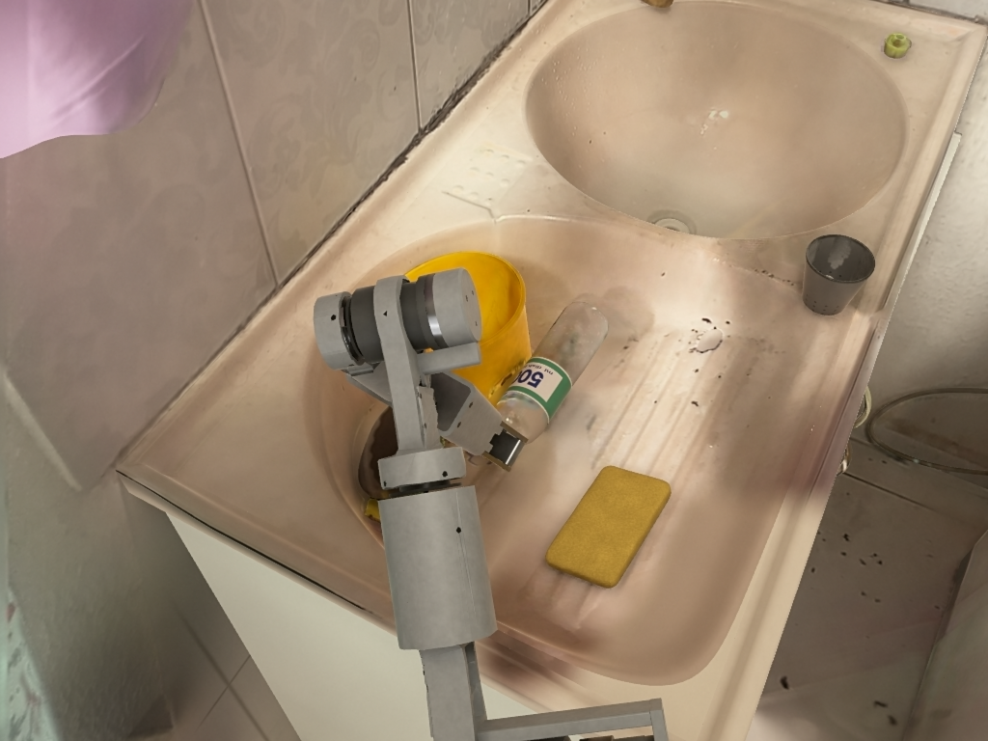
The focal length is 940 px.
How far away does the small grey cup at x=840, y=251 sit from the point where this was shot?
approximately 0.919 meters

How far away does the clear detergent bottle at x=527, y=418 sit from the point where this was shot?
approximately 0.908 meters

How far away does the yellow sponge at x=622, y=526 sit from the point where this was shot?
approximately 0.828 meters

